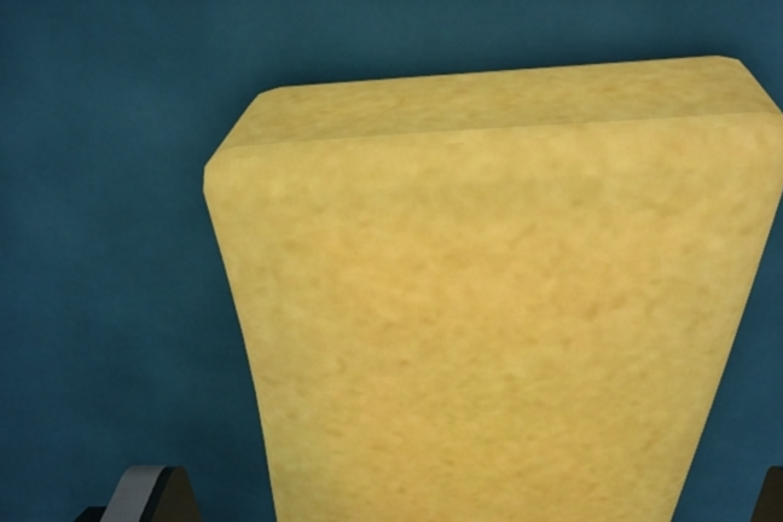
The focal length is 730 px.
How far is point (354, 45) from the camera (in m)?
0.112
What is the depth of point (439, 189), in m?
0.091
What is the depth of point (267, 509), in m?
0.174
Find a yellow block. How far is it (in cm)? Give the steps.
Position in the image: (517, 267)
Endpoints: (239, 320), (752, 284)
Apparent size = √((752 − 239)² + (320 − 284)²) = 514 px
Physical size ≈ 7.2 cm
Distance from the camera = focal length × physical size / apparent size = 730 × 7.2 / 514 = 10.2 cm
